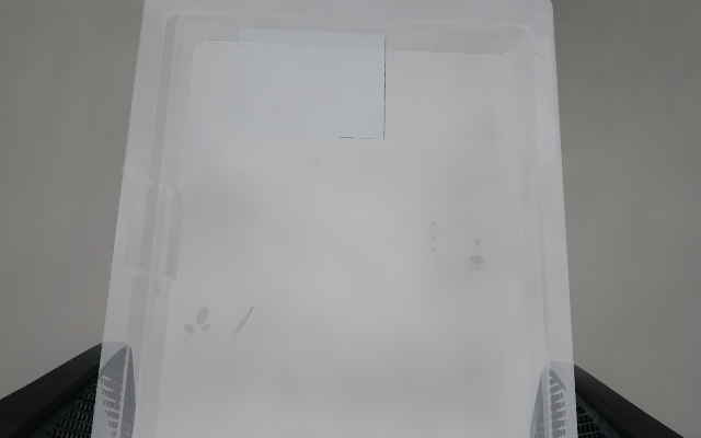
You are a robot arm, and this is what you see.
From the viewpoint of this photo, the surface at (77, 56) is 21cm away.
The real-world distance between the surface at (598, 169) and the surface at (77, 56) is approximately 21cm.
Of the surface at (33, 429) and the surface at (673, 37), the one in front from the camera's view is the surface at (33, 429).
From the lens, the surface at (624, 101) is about 22cm away.
